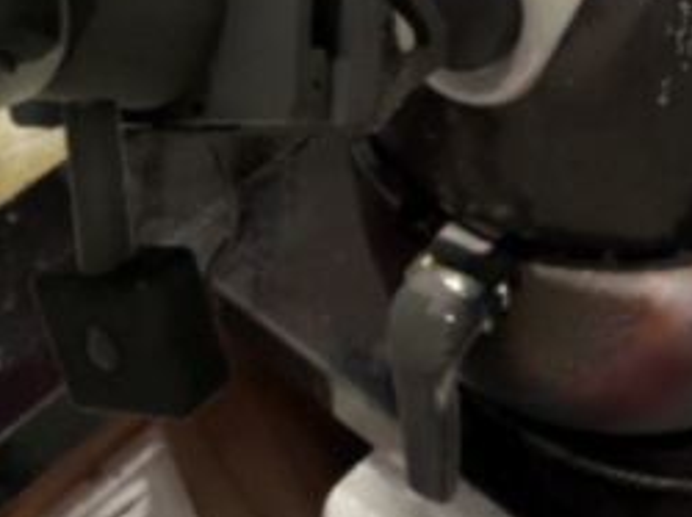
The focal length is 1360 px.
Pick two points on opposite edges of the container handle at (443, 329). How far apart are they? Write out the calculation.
Real size ~ 11.0 cm
Edges: (405, 466), (471, 235)
Apparent size = sqrt((471 - 405)**2 + (466 - 235)**2) = 240 px
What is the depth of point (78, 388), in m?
0.36
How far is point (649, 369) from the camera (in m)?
0.57
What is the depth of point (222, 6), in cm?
35.3
